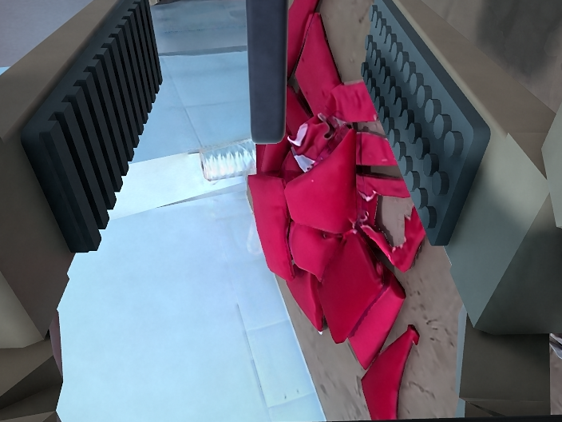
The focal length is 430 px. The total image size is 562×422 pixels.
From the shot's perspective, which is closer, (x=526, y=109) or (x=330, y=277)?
(x=526, y=109)

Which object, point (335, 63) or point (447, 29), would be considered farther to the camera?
point (335, 63)

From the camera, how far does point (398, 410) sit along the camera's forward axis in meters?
0.69

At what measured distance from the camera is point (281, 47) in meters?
0.13

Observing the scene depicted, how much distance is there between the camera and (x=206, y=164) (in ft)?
3.64

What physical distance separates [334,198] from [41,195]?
1.866 ft

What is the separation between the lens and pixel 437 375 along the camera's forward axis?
56.8 cm

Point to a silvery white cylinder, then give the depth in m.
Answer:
(231, 164), 1.130 m

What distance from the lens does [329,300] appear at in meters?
0.75

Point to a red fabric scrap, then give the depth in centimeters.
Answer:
(361, 268), 62.1 centimeters

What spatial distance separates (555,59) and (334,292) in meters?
0.48

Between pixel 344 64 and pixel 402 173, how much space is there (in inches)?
23.55

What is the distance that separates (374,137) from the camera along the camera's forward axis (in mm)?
565

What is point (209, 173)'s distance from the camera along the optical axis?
111.9 centimetres

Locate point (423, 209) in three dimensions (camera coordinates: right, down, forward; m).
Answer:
(0.020, 0.000, 0.060)

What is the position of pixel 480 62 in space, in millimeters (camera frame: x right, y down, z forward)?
(28, -21, 59)

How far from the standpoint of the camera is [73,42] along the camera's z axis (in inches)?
2.44

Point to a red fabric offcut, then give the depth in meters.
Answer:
(401, 258), 0.580 meters

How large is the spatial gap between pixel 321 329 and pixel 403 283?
0.36m

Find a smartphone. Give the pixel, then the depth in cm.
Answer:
[264, 42], 13.1 cm

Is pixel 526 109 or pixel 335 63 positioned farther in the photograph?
pixel 335 63
